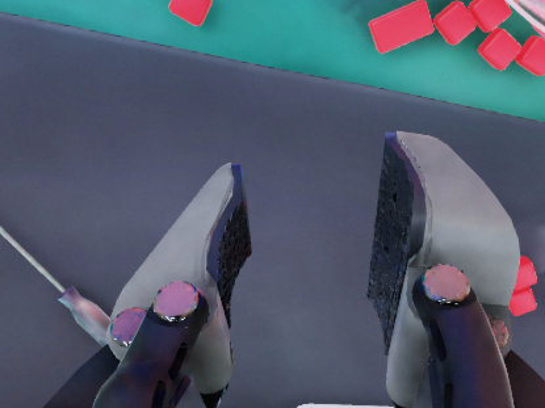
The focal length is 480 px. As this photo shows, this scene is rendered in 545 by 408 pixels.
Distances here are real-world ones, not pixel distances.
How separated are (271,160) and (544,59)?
0.110 meters

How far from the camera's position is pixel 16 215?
212 millimetres

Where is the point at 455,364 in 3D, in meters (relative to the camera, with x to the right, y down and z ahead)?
(0.027, 0.023, 0.069)

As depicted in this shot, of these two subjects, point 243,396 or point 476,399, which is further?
point 243,396

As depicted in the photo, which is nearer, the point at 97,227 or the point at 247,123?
the point at 247,123

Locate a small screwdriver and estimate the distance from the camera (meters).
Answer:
(95, 314), 0.222 meters

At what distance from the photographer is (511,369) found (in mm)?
87

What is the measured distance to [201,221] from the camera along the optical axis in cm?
10.9

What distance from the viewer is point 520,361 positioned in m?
0.088

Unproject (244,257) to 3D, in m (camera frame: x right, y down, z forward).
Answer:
(-0.007, 0.014, 0.125)

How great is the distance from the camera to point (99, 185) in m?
0.205

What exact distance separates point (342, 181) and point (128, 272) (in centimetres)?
10.2

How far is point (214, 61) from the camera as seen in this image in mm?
183

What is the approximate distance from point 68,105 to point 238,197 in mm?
111

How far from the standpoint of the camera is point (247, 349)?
0.233 meters

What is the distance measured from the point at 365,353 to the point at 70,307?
13.6cm

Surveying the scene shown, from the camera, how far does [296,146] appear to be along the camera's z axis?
193 mm

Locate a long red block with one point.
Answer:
[390,26]

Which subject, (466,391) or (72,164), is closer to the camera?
(466,391)
